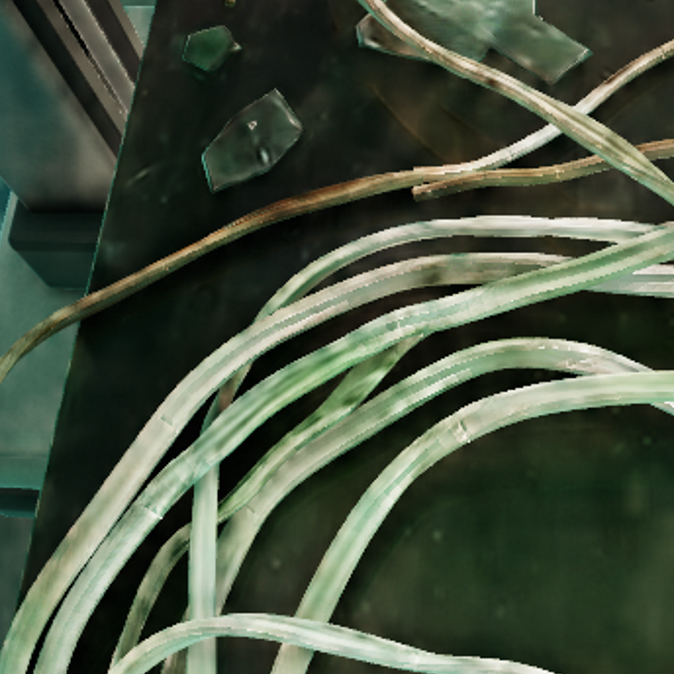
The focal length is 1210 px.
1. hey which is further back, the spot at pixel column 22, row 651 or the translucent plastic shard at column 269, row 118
The translucent plastic shard at column 269, row 118
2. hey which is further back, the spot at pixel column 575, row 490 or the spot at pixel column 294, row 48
The spot at pixel column 294, row 48
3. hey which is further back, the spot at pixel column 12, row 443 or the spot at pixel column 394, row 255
The spot at pixel column 12, row 443
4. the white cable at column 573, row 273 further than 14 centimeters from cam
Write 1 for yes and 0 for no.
1
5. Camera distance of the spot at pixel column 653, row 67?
36.8 centimeters
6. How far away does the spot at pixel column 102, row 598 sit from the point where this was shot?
33.4 centimeters
